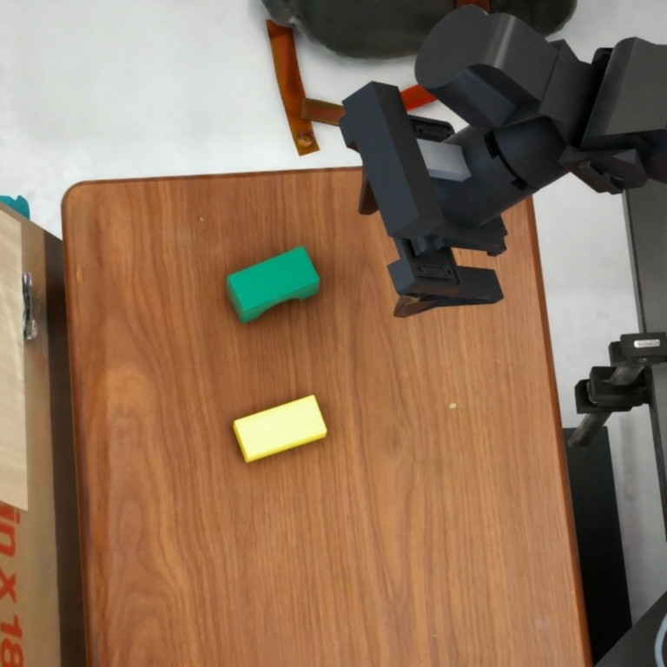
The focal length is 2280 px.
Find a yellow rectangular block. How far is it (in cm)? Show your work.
Location: (273, 434)
Edge pixels: (238, 442), (321, 415)
Span in the image = √((321 - 238)² + (442 - 415)²) = 87 px
Physical span ≈ 6.1 cm
Distance = focal length × physical span / span in the image = 2280 × 6.1 / 87 = 159.9 cm
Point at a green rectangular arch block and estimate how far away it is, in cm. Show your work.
Location: (275, 274)
Edge pixels: (231, 301), (314, 267)
Span in the image = √((314 - 231)² + (301 - 267)²) = 90 px
Physical span ≈ 6.4 cm
Distance = focal length × physical span / span in the image = 2280 × 6.4 / 90 = 162.1 cm
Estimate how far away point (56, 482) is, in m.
1.65
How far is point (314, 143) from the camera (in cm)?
250.5
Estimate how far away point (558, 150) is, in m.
1.35
